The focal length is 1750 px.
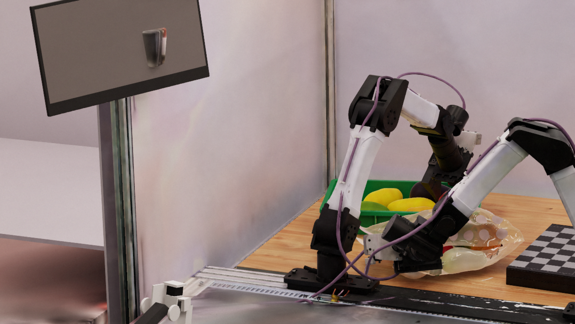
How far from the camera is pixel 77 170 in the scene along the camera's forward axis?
4.605 m

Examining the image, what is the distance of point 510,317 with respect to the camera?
3.548 meters

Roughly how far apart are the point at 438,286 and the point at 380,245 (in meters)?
0.245

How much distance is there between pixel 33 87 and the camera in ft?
15.874

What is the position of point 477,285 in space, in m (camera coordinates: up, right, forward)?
(-0.264, 0.406, 3.736)

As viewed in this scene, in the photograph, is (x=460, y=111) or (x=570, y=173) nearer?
(x=570, y=173)

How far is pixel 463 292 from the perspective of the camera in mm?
3702

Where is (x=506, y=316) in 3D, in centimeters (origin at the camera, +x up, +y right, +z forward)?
(-31.2, 44.4, 355.3)

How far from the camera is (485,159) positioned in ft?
11.236

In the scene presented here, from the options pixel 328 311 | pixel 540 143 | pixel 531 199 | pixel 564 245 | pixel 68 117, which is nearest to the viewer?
pixel 540 143

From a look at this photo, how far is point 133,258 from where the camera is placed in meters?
3.583

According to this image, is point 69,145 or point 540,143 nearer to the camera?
point 540,143

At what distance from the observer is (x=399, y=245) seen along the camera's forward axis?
11.412 ft

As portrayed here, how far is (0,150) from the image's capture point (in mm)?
4798

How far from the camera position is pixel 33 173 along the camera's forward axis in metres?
4.593

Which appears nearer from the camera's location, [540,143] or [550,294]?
[540,143]

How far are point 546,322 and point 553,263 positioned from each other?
0.839 feet

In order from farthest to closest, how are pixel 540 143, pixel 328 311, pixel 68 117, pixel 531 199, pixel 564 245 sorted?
pixel 68 117
pixel 531 199
pixel 564 245
pixel 328 311
pixel 540 143

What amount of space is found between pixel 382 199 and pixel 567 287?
0.636m

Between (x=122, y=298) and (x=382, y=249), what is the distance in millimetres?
543

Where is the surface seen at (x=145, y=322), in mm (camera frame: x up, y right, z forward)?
(-268, -237, 2929)

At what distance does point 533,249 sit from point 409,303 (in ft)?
1.205

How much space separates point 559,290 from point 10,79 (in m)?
1.852
